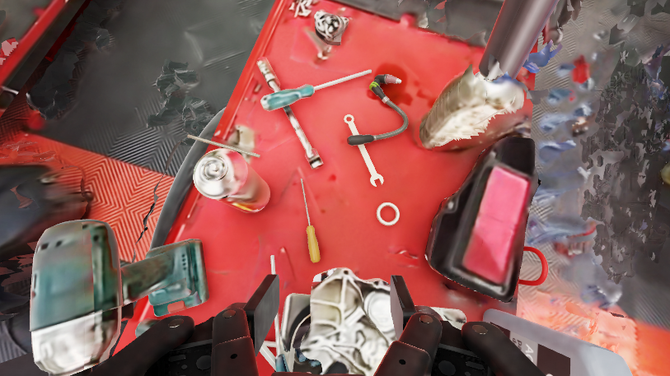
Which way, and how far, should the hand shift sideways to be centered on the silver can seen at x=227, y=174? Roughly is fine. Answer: left 0.14 meters
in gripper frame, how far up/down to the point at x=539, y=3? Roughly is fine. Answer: up 0.22 meters
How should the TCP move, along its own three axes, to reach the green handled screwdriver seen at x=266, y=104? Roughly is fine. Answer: left 0.14 meters, up 0.17 meters, forward 0.31 meters
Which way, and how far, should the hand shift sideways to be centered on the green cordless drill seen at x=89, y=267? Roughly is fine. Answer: left 0.22 meters
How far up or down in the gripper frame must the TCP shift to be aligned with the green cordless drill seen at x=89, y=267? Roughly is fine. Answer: down 0.02 meters
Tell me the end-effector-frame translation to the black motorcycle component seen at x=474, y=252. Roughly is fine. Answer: right 0.20 meters, down 0.08 meters, forward 0.27 meters
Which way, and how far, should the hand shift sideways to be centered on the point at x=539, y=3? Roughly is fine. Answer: right 0.18 meters
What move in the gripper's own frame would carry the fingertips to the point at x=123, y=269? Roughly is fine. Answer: left 0.24 meters, down 0.05 meters, forward 0.12 meters
